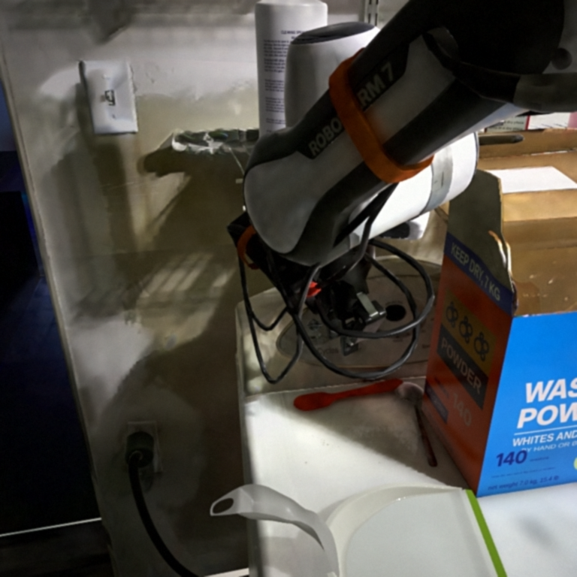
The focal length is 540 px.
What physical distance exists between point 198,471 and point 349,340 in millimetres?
826

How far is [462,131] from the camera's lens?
9.76 inches

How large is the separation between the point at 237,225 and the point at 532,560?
45.1 centimetres

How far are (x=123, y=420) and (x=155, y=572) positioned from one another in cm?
50.5

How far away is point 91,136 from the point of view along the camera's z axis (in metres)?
0.92

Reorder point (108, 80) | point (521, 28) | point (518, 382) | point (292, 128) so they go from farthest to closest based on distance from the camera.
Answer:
point (108, 80)
point (518, 382)
point (292, 128)
point (521, 28)

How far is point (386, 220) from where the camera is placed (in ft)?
1.25

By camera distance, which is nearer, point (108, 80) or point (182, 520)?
point (108, 80)

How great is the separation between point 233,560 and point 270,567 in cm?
101.9

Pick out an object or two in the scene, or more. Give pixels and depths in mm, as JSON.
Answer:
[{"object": "metal spoon", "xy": [413, 394], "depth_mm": 767}, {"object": "red spatula", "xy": [306, 402], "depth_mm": 775}, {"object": "dustpan", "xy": [422, 544], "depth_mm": 569}, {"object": "dark utensil", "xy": [491, 140], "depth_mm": 644}]

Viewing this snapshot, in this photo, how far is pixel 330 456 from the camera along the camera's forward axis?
0.68m

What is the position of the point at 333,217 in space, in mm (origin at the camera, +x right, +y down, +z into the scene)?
(28, -43, 330)

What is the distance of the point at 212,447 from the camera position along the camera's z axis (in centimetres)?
127.3

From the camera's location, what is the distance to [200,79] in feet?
3.02

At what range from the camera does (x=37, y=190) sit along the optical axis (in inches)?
37.11

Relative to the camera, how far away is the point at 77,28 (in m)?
0.85

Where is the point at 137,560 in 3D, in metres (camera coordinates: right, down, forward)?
(-0.383, 0.691, 1.383)

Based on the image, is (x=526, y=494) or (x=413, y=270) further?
(x=413, y=270)
